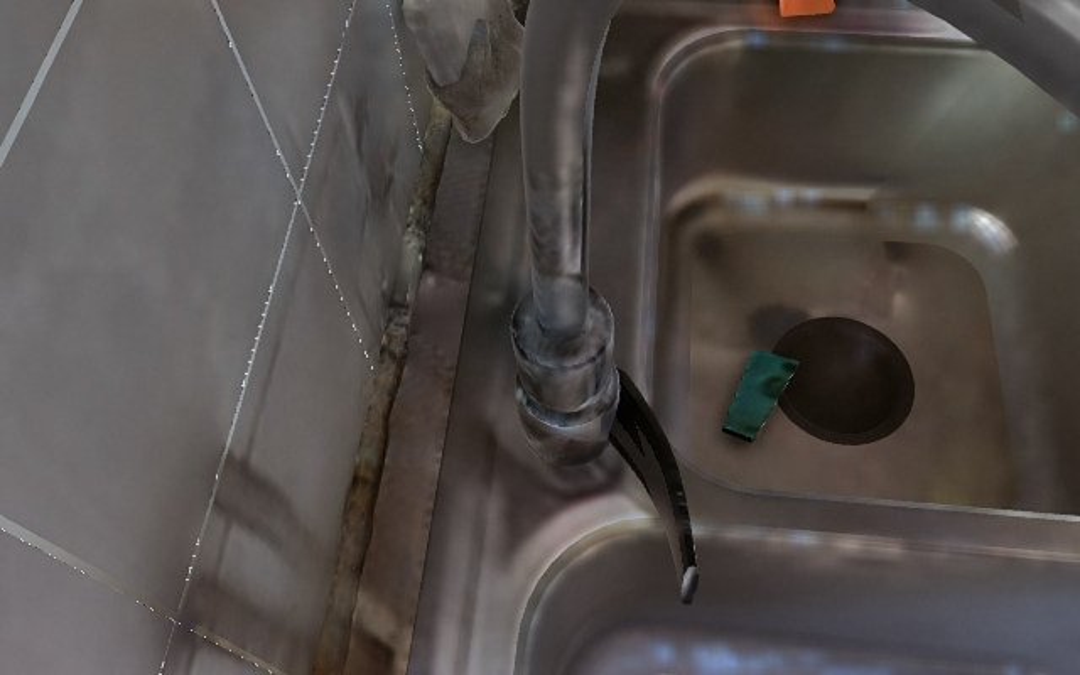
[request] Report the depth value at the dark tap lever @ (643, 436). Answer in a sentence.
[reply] The dark tap lever @ (643, 436) has a depth from the camera of 0.391 m.
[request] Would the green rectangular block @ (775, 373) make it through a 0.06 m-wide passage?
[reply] yes
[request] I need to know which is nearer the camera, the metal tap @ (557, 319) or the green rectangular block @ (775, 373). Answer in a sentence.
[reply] Checking the metal tap @ (557, 319) against the green rectangular block @ (775, 373), the one with less depth is the metal tap.
